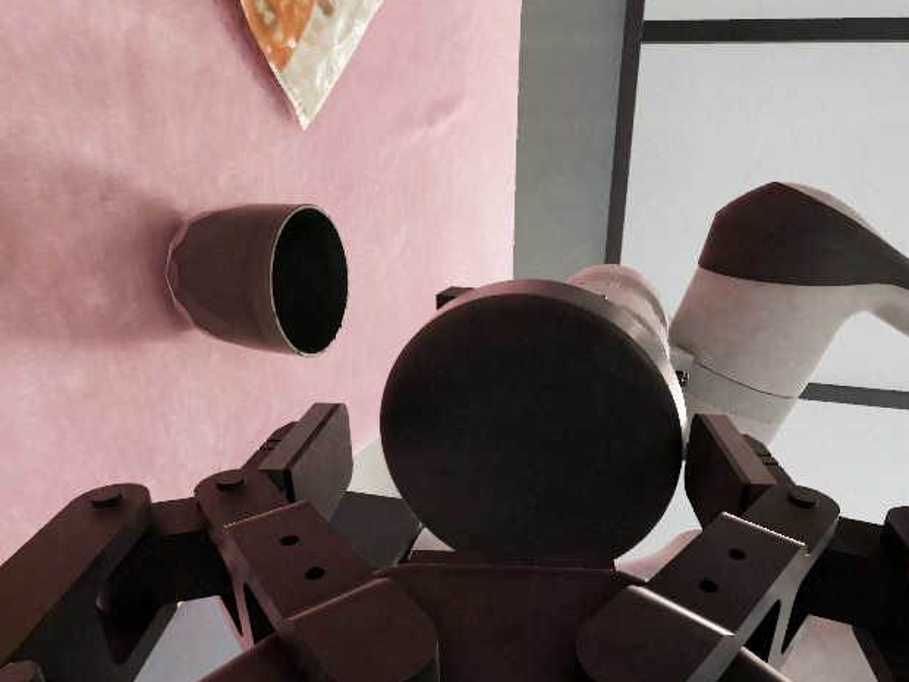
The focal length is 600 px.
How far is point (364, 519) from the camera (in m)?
0.72
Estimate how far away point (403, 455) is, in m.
0.16
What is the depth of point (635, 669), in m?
0.06
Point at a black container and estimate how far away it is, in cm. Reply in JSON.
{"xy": [286, 266], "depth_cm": 34.0}
